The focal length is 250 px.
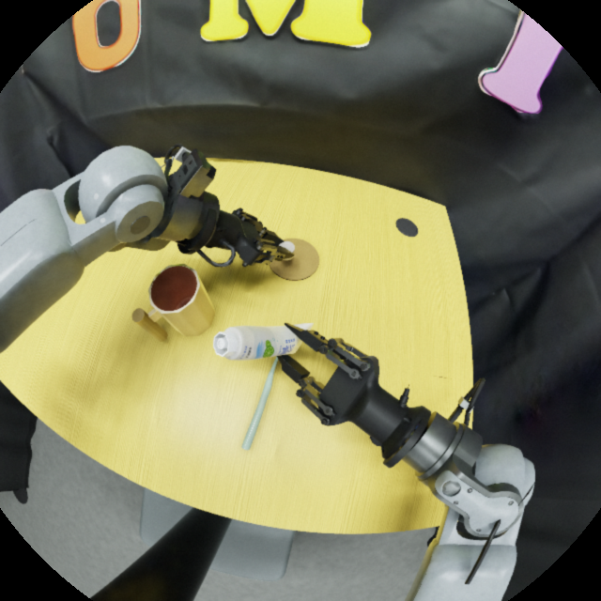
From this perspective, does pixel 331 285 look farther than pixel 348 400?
Yes

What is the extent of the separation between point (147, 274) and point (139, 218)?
313 mm

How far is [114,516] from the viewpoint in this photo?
0.665 meters

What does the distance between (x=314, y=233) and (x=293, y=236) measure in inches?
1.79

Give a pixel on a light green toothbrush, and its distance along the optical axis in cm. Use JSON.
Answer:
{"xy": [268, 385], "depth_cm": 36.9}

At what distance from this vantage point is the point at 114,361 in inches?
14.33

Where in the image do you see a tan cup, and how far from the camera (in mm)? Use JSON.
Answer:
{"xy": [176, 283], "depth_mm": 378}

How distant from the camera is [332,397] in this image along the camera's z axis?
0.257 m

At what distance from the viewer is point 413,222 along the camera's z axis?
57.6 cm

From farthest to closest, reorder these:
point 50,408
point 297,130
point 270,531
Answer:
point 270,531 → point 297,130 → point 50,408

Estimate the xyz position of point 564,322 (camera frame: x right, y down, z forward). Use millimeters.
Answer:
(757, 63, 432)

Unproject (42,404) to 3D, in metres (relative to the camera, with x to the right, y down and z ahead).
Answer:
(-0.540, 0.217, 0.293)

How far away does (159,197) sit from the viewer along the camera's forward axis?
0.193 metres

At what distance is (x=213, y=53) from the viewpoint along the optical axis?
0.349 m

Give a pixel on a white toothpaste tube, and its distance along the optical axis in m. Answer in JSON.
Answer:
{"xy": [257, 346], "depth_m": 0.241}

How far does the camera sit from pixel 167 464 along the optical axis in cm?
30.3

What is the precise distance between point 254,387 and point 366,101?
0.576 metres

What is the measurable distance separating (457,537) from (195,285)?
48.6 cm

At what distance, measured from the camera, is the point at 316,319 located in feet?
1.434

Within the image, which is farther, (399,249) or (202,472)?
(399,249)
